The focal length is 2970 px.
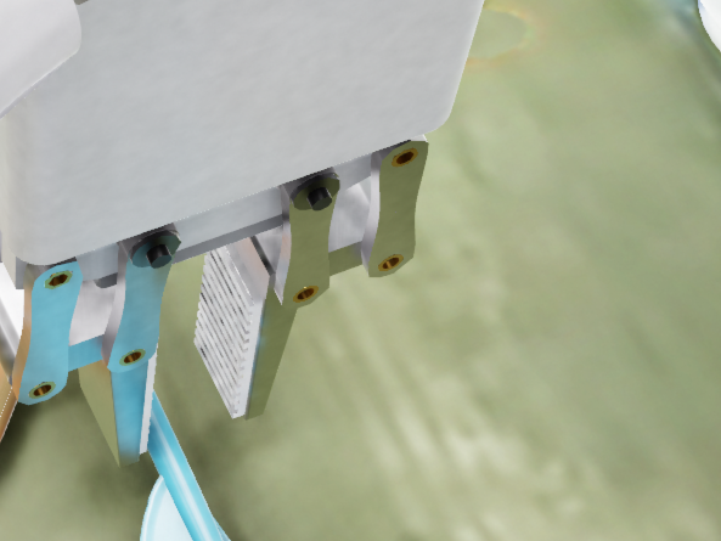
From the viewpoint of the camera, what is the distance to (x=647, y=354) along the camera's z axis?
72.8 centimetres

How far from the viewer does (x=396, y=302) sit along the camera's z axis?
2.394 ft

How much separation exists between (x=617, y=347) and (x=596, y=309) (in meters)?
0.012

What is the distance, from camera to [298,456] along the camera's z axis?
704mm

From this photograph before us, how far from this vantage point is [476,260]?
73.8cm

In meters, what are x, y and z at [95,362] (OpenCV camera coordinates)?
(-0.057, 0.020, 0.644)

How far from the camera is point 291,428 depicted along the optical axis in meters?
0.707

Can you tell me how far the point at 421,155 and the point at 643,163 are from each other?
17.2 centimetres

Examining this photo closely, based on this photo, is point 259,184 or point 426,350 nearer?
point 259,184

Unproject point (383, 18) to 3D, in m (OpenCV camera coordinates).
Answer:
(0.004, -0.045, 0.536)

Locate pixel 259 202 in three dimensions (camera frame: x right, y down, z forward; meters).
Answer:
(-0.020, -0.014, 0.594)

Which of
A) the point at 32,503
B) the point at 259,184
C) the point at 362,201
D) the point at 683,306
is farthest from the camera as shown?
the point at 683,306

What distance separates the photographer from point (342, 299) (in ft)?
2.390

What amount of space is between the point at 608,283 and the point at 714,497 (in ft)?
0.208

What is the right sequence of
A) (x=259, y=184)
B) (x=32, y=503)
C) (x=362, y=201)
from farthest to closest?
(x=32, y=503) → (x=362, y=201) → (x=259, y=184)

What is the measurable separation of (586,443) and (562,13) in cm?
13.0

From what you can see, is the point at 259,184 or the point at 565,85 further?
the point at 565,85

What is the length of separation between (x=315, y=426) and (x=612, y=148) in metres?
0.114

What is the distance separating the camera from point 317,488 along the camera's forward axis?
0.699 m

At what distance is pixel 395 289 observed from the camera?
2.400 ft

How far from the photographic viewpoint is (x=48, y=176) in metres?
0.530

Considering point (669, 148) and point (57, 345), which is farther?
point (669, 148)

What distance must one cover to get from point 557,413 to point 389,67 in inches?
7.25
